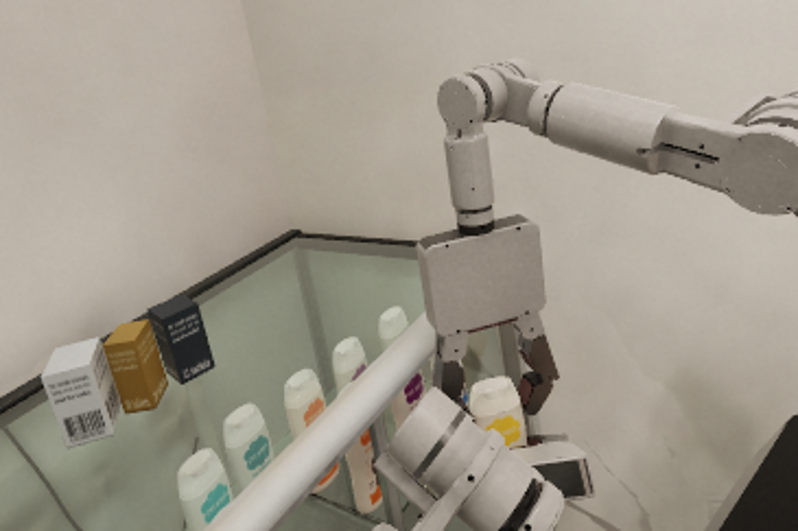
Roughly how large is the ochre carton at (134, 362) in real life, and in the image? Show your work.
True size ~ 12.7 cm
Endpoints: (123, 323), (149, 410)
Size in the image = sqrt((149 - 123)**2 + (410 - 323)**2) = 91 px
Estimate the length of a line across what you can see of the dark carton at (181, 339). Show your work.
True size ~ 12.2 cm
Endpoints: (170, 299), (193, 377)
Size in the image = sqrt((193 - 170)**2 + (377 - 299)**2) = 81 px
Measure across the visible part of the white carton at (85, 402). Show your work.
True size ~ 13.4 cm
Endpoints: (66, 345), (98, 440)
Size in the image = sqrt((98 - 66)**2 + (440 - 345)**2) = 100 px
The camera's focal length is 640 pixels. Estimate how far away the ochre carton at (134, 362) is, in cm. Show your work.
Depth = focal length * true size / size in the image = 640 * 12.7 / 91 = 89.3 cm
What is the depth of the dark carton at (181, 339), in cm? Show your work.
Depth = focal length * true size / size in the image = 640 * 12.2 / 81 = 96.4 cm
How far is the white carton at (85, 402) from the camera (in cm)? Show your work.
Depth = focal length * true size / size in the image = 640 * 13.4 / 100 = 85.8 cm
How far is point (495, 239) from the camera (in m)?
0.80
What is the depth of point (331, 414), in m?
0.80
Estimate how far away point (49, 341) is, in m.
1.06
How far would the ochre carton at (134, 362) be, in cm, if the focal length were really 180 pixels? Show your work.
Depth = focal length * true size / size in the image = 180 * 12.7 / 91 = 25.1 cm
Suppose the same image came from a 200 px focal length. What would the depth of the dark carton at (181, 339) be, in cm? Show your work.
Depth = focal length * true size / size in the image = 200 * 12.2 / 81 = 30.1 cm
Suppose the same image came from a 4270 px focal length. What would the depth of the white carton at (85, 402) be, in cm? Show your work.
Depth = focal length * true size / size in the image = 4270 * 13.4 / 100 = 572.2 cm
